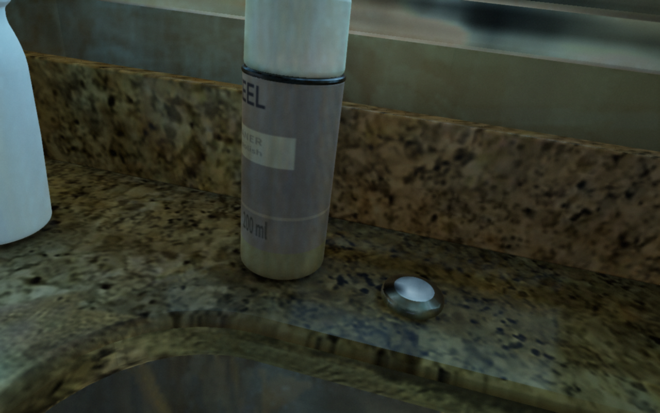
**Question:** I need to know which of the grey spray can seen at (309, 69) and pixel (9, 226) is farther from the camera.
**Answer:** pixel (9, 226)

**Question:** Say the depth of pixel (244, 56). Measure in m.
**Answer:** 0.231

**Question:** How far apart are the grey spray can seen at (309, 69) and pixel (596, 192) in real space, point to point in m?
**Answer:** 0.231

